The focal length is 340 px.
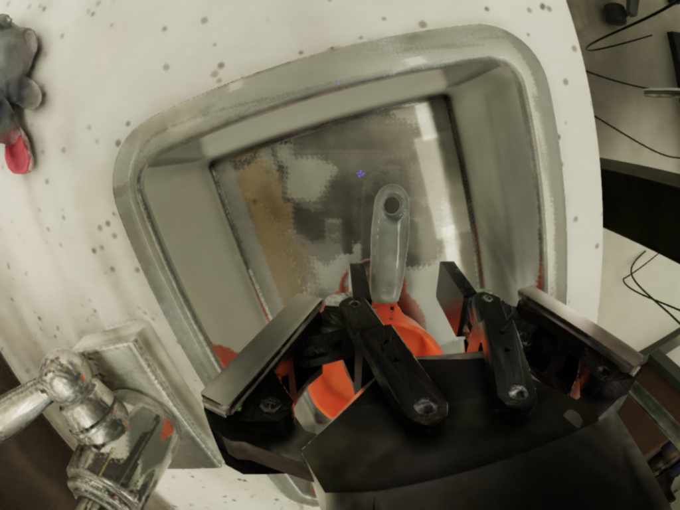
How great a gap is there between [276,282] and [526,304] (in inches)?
5.67

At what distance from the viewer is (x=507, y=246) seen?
166 millimetres

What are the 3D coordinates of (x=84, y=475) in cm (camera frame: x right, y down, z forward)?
(-10.2, 8.8, 8.9)

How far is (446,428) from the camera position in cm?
7.3

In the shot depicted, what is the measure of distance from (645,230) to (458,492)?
0.398 m

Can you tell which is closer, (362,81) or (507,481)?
(507,481)

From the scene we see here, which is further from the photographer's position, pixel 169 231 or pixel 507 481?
pixel 169 231

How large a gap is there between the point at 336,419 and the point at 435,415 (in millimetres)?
25

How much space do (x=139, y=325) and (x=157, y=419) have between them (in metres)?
0.045

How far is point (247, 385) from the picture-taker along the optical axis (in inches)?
3.17

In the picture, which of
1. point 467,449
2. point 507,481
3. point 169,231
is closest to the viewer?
point 507,481

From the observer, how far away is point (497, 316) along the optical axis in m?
0.114

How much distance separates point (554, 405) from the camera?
0.252ft

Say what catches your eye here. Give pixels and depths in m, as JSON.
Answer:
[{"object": "tap lever", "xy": [70, 370], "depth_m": 0.100}]

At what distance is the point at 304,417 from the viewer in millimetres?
231

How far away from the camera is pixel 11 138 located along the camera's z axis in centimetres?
9.8

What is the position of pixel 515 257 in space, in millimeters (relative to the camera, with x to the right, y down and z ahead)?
(90, 1, 159)

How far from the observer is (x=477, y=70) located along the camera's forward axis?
121mm
